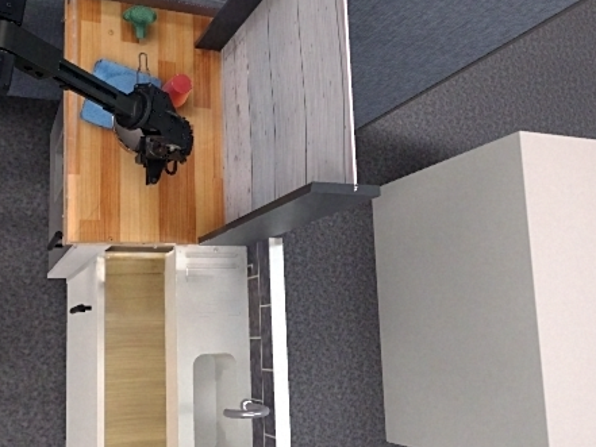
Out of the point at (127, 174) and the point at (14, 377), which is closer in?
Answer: the point at (127, 174)
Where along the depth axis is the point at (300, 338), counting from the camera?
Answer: 5.8 feet
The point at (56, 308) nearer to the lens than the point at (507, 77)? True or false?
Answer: true
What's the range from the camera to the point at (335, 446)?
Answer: 5.8 feet
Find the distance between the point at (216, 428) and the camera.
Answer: 3.7 feet
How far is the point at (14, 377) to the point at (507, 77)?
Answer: 5.8 feet
